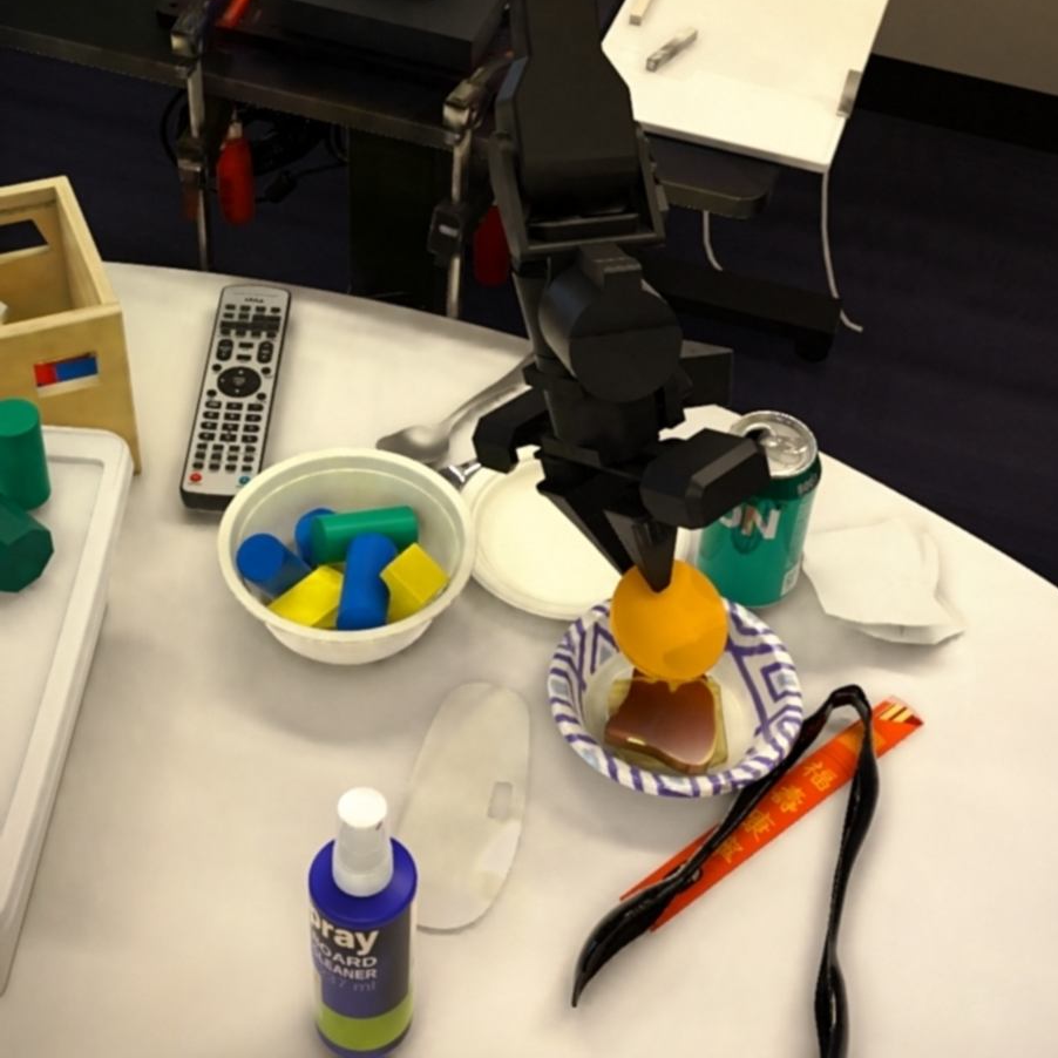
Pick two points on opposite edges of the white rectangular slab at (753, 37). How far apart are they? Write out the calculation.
True size ≈ 18.4 cm
Edges: (621, 6), (865, 64)
Apparent size = √((865 - 621)² + (64 - 6)²) = 251 px
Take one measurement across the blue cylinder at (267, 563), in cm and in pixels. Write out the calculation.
True size ≈ 4.1 cm
Edges: (242, 541), (293, 586)
Apparent size = √((293 - 242)² + (586 - 541)²) = 68 px
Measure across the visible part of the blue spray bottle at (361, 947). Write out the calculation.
True size ≈ 5.0 cm
Edges: (311, 947), (414, 947)
Apparent size = 414 - 311 = 103 px
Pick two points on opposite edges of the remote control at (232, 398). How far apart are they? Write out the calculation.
True size ≈ 5.0 cm
Edges: (200, 391), (273, 407)
Apparent size = √((273 - 200)² + (407 - 391)²) = 75 px
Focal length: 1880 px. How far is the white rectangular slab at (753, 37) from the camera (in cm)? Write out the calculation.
Distance = focal length · true size / apparent size = 1880 · 18.4 / 251 = 137.8 cm
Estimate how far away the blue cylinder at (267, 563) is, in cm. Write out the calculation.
Distance = focal length · true size / apparent size = 1880 · 4.1 / 68 = 113.4 cm
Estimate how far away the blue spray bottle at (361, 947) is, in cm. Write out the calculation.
Distance = focal length · true size / apparent size = 1880 · 5.0 / 103 = 91.3 cm
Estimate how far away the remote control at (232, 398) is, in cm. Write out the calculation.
Distance = focal length · true size / apparent size = 1880 · 5.0 / 75 = 125.3 cm
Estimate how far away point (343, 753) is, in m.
1.090
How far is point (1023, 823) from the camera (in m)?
1.097
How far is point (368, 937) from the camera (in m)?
0.871
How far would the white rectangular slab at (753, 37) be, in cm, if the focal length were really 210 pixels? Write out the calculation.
Distance = focal length · true size / apparent size = 210 · 18.4 / 251 = 15.4 cm
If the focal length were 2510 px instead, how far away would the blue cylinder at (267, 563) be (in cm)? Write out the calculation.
Distance = focal length · true size / apparent size = 2510 · 4.1 / 68 = 151.3 cm
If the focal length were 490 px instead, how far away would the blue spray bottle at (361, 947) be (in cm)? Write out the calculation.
Distance = focal length · true size / apparent size = 490 · 5.0 / 103 = 23.8 cm
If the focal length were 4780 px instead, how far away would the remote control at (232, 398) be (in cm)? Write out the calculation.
Distance = focal length · true size / apparent size = 4780 · 5.0 / 75 = 318.7 cm
